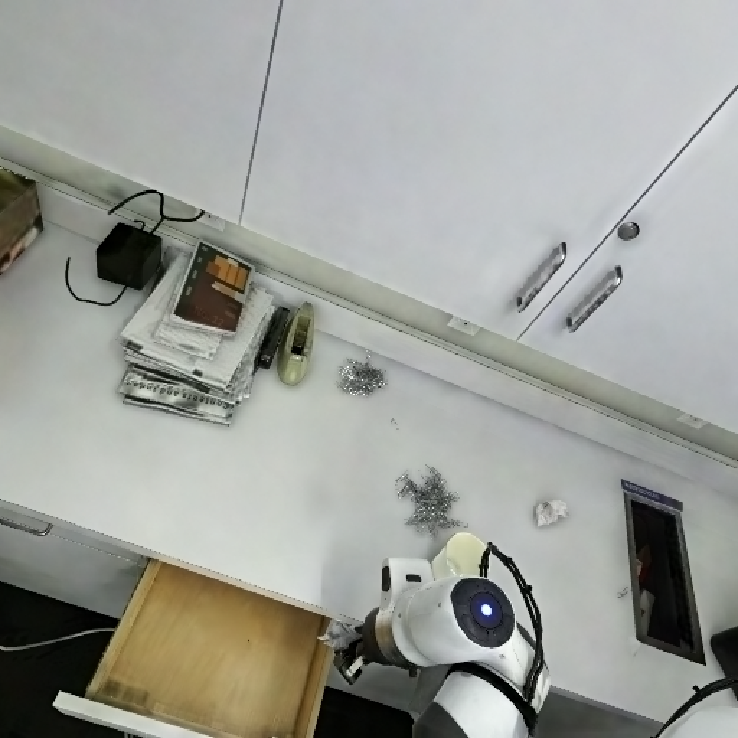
What distance separates the booklet near x=205, y=300 from the camera, in meters?
1.094 m.
Distance from the crumpled white paper near x=339, y=632 to the surface at x=202, y=686, in meters?
0.317 m.
the depth at the black box near x=114, y=257, in meters?
1.131 m.
Which is closer to the camera if you compare the crumpled white paper near x=339, y=632 and the surface at x=363, y=163?
The surface at x=363, y=163.
How far into the scene is the surface at x=572, y=108, counting from the camera, in meters?
0.549 m.
